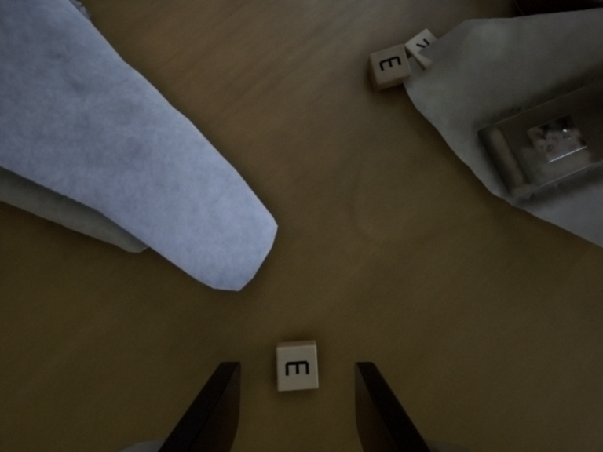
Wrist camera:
<question>Give me the depth of the point at <462, 275>.</question>
<answer>I'd estimate 103 millimeters.</answer>
<question>please estimate depth for the point at <211, 13></question>
<answer>Looks like 116 millimeters.</answer>
<question>How far from the camera would you say the point at <498, 356> is?</question>
<answer>I'd estimate 99 millimeters.</answer>
